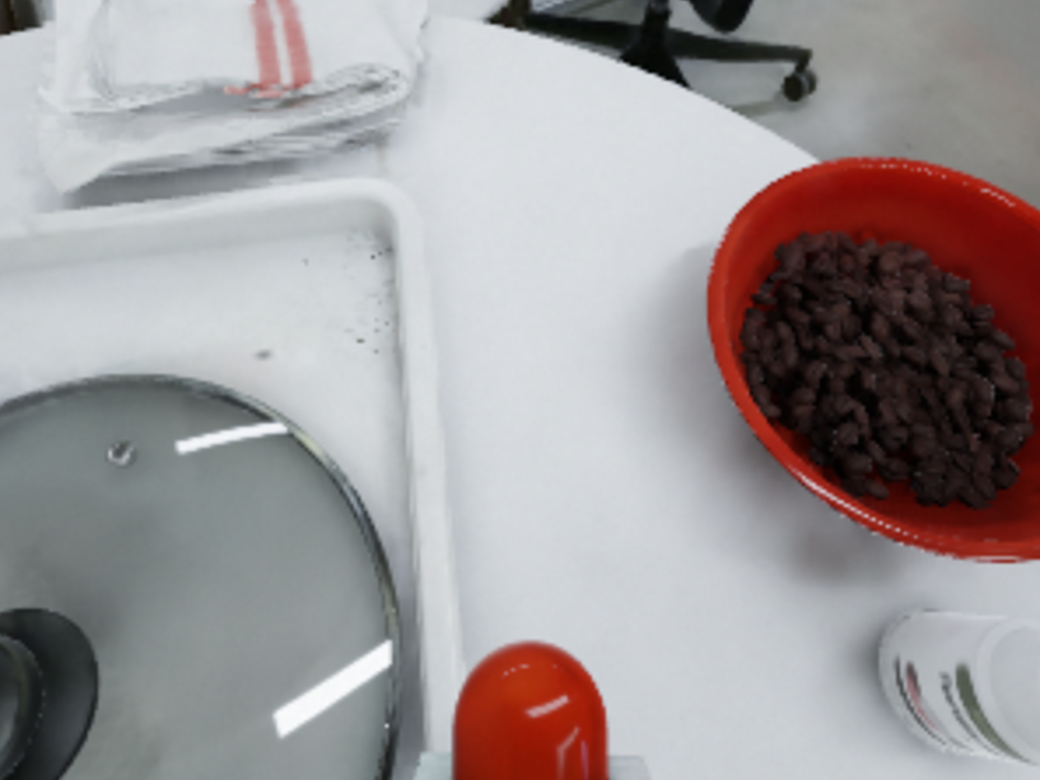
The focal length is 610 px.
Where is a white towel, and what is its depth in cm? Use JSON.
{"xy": [344, 29], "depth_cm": 31.7}
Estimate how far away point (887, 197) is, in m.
0.271
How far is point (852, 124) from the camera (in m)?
1.345
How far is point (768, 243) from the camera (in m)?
0.272
